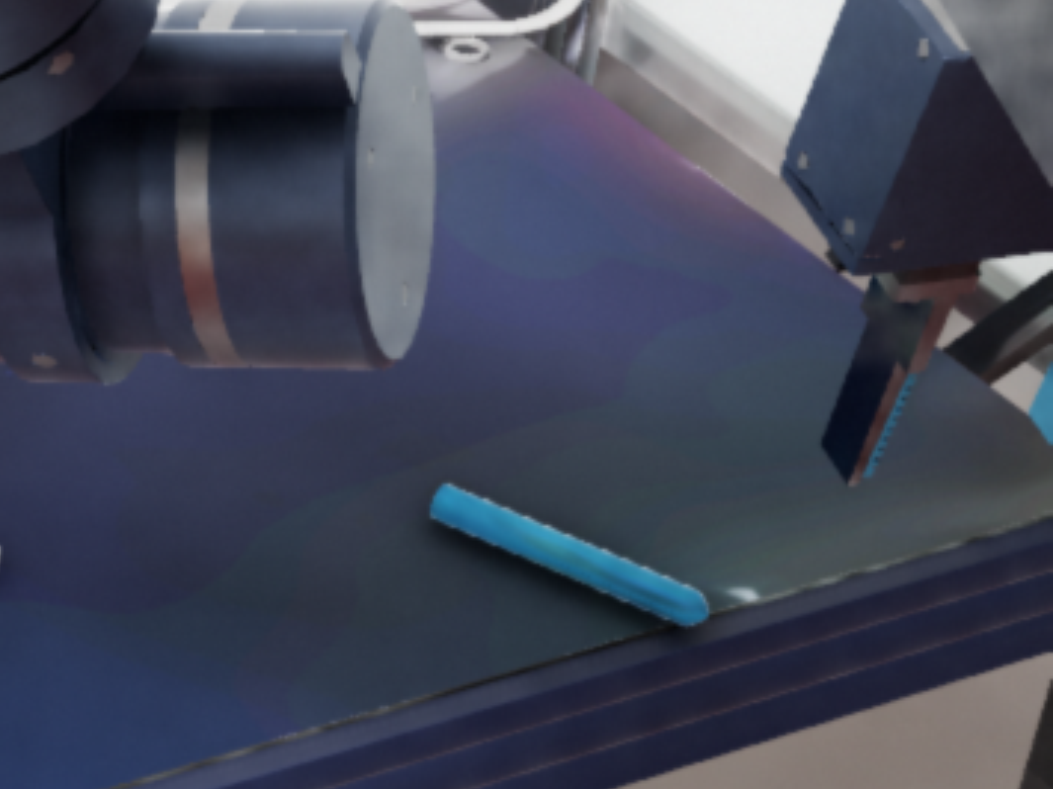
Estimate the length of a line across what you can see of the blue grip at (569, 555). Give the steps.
Real size ~ 9.6 cm
Opposite edges: (433, 497), (708, 615)
Apparent size = sqrt((708 - 433)**2 + (615 - 497)**2) = 299 px
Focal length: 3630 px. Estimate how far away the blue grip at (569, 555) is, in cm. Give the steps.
Depth = focal length * real size / apparent size = 3630 * 9.6 / 299 = 116.5 cm
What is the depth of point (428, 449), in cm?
120.3
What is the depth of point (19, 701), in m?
1.066
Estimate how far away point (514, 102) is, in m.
1.422
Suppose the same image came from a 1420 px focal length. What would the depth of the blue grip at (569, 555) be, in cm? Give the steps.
Depth = focal length * real size / apparent size = 1420 * 9.6 / 299 = 45.6 cm
